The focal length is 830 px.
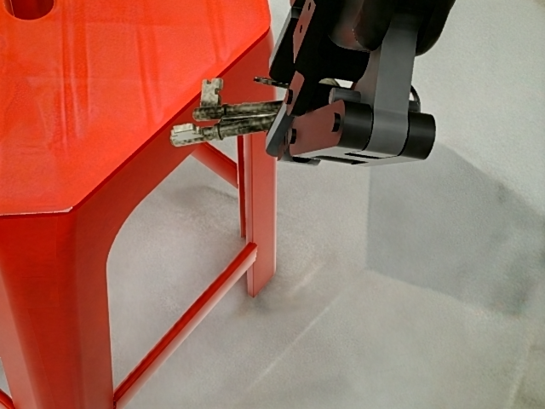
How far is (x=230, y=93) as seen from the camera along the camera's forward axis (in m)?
0.602

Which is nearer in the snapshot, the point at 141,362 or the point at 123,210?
the point at 123,210

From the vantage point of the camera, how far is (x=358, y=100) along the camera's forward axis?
8.61 inches

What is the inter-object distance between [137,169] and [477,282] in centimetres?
60.1

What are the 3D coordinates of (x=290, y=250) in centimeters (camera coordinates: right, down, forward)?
(2.2, 5.5, 101.4)

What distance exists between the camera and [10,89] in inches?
21.24

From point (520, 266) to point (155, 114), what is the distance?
0.649m

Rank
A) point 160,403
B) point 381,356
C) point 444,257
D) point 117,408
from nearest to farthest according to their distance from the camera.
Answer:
point 117,408 < point 160,403 < point 381,356 < point 444,257

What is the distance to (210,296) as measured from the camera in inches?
32.15

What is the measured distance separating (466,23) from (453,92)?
138 mm

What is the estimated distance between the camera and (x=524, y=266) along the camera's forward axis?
104.8 cm

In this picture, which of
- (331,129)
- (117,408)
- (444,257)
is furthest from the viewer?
(444,257)

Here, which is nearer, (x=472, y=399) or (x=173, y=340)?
(x=173, y=340)

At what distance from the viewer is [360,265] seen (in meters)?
1.016

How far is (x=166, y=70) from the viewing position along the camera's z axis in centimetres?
56.5

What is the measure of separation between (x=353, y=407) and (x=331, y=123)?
76.1 centimetres

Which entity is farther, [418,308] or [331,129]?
[418,308]

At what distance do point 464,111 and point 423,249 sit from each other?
23.6 cm

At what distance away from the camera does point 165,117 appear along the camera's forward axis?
0.546 m

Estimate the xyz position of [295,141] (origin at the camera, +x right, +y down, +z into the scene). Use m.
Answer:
(0.007, -0.019, 0.254)

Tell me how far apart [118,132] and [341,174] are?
57.7 cm

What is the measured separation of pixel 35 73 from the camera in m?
0.549

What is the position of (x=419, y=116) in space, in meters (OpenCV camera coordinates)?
(0.037, -0.022, 0.210)
